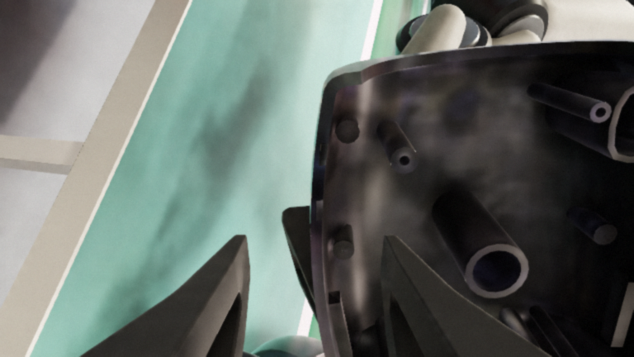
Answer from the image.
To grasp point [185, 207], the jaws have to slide left.
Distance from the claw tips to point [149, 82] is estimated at 138 millimetres.
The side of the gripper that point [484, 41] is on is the right.
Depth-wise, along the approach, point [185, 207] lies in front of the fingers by 108 millimetres.
